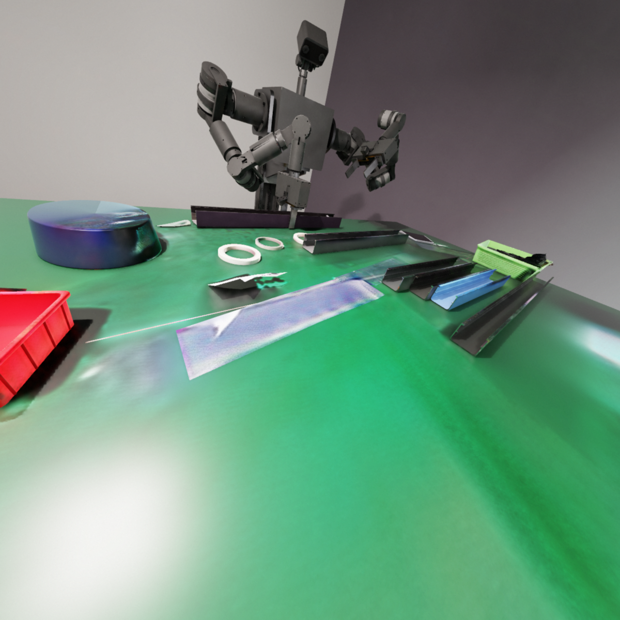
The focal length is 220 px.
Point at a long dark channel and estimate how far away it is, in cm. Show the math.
Position in the image: (214, 217)
Edges: (191, 215), (289, 221)
Apparent size = √((289 − 191)² + (221 − 215)²) = 98 px
Real size ≈ 33.3 cm
Depth = focal length × real size / apparent size = 220 × 33.3 / 98 = 74.8 cm
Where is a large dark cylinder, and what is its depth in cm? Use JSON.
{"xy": [133, 232], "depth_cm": 44.5}
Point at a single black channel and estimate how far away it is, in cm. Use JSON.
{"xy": [467, 333], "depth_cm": 52.8}
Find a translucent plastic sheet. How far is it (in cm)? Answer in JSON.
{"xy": [231, 332], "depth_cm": 37.1}
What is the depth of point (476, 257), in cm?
108.6
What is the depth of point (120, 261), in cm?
44.1
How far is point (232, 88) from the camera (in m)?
0.856
